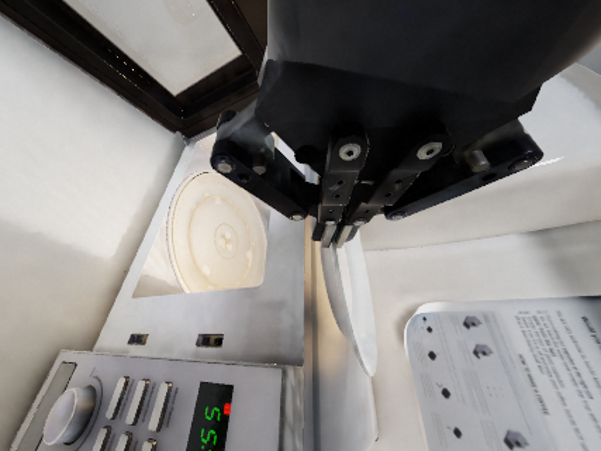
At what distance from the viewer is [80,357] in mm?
174

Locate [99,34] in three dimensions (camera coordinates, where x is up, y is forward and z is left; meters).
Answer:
(0.222, 0.234, 0.237)

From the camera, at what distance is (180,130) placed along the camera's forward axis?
368mm

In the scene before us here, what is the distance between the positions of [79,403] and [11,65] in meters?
0.33

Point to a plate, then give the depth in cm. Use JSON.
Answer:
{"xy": [356, 323], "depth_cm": 24.5}

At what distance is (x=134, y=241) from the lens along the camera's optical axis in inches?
11.20

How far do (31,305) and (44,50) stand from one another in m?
0.29

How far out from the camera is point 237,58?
28.8 centimetres

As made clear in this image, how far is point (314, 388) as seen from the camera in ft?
0.47

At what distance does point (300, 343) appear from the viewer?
0.14 m

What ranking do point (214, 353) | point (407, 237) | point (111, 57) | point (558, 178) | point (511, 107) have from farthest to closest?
point (407, 237) > point (558, 178) > point (111, 57) > point (214, 353) > point (511, 107)

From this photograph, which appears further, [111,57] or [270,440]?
[111,57]

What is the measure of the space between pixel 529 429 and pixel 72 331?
0.52 meters

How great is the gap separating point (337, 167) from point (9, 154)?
0.32 metres

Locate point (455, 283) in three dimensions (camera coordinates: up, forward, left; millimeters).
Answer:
(-93, 380, -239)

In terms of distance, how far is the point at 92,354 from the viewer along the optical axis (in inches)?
6.73

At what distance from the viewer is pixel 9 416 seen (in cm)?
16.1

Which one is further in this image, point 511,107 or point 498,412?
point 498,412
